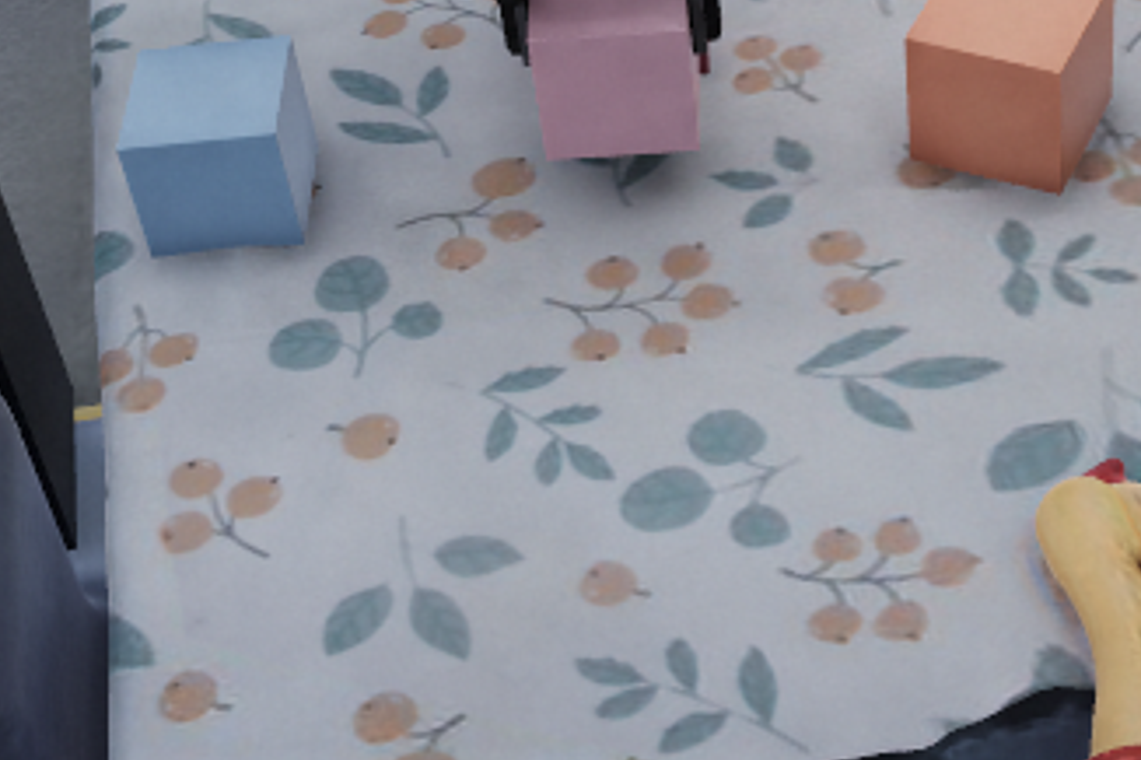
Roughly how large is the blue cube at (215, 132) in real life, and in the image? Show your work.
True size ≈ 9.3 cm
Edge pixels: (207, 42), (226, 248)
Size in pixels = √((226 - 207)² + (248 - 42)²) = 207 px
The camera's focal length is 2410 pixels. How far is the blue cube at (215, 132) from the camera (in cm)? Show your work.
Distance from the camera = focal length × true size / size in pixels = 2410 × 9.3 / 207 = 108.3 cm
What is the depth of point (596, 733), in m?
0.87
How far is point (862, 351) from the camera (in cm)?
99.2
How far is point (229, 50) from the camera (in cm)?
108.8
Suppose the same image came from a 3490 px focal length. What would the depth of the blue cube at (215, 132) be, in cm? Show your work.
Distance from the camera = focal length × true size / size in pixels = 3490 × 9.3 / 207 = 156.8 cm
